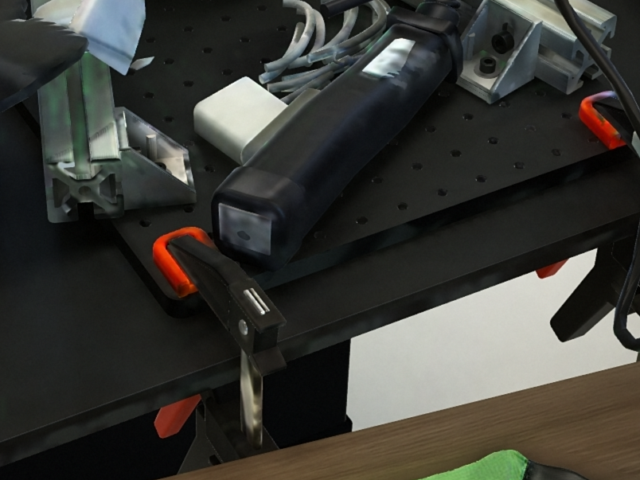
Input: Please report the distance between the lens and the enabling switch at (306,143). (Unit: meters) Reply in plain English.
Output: Maybe 0.875 m.
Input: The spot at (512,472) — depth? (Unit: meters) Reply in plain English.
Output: It's about 0.832 m away.
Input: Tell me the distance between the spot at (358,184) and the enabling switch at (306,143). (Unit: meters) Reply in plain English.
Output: Around 0.069 m.
